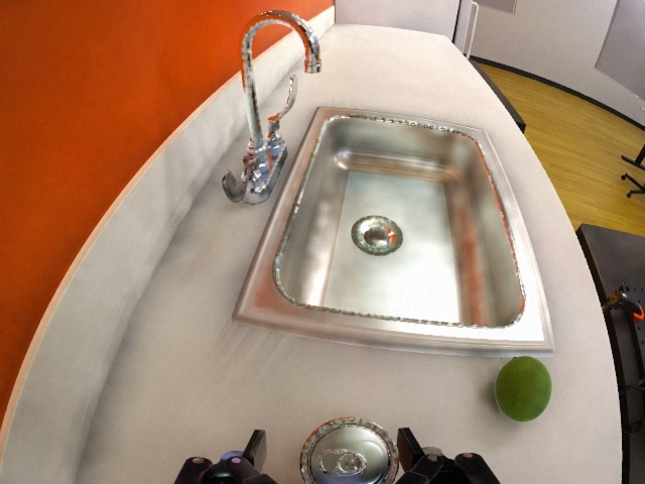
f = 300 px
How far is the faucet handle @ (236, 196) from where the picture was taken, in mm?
293 mm
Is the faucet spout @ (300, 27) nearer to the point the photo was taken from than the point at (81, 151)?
No
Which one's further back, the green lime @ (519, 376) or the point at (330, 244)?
The point at (330, 244)
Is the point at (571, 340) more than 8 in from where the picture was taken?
Yes
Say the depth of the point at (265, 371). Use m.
0.259 m
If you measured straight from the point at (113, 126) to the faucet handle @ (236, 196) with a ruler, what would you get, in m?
0.156 m
